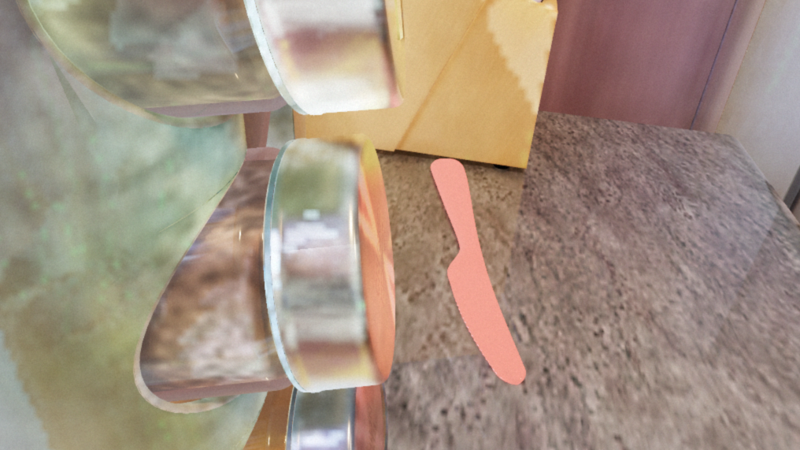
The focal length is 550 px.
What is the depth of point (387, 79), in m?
0.063
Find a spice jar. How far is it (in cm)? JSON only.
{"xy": [322, 279], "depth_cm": 7.8}
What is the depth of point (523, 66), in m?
0.334
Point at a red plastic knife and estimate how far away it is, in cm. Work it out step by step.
Location: (475, 286)
Opposite edges: (449, 280), (486, 269)
Span in the image = √((486 − 449)² + (280 − 269)²) = 39 px
Actual span ≈ 2.1 cm
Depth = focal length × actual span / span in the image = 550 × 2.1 / 39 = 29.6 cm
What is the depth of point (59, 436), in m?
0.076
